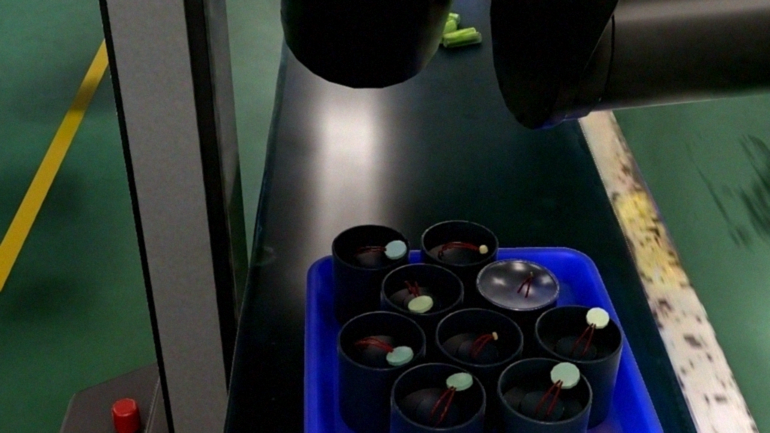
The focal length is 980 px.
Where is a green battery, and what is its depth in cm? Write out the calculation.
Location: (477, 37)
Endpoints: (443, 43), (481, 37)
Apparent size = √((481 - 443)² + (43 - 37)²) = 38 px
True size ≈ 5.2 cm
Depth = focal length · true size / apparent size = 980 · 5.2 / 38 = 134.1 cm
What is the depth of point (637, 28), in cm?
39.5
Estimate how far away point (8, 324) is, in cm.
197.6
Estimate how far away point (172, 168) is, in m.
0.975
